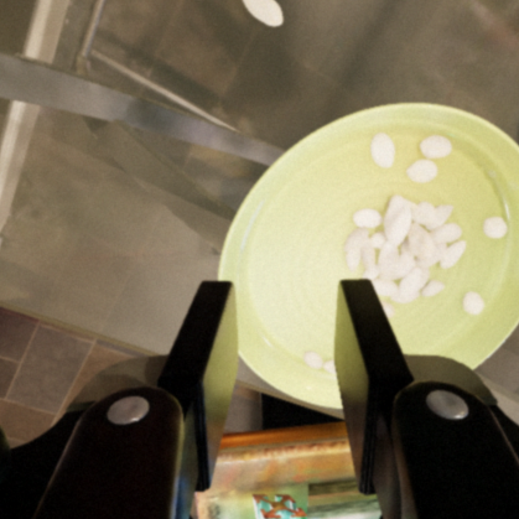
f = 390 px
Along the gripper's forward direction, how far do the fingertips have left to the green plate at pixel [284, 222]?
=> approximately 12.3 centimetres
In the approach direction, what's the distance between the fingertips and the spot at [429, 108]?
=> approximately 10.8 centimetres
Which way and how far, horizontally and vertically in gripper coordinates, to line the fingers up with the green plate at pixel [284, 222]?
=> right by 0.1 centimetres; down by 1.0 centimetres
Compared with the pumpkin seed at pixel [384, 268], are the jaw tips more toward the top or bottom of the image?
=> bottom
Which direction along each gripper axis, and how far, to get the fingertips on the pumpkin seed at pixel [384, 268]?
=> right by 5.9 centimetres; down by 3.9 centimetres; forward by 12.8 centimetres
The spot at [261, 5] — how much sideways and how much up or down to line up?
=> left by 0.9 centimetres; up by 8.9 centimetres
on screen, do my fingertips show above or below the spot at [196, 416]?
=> above
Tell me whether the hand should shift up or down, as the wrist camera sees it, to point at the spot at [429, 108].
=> up
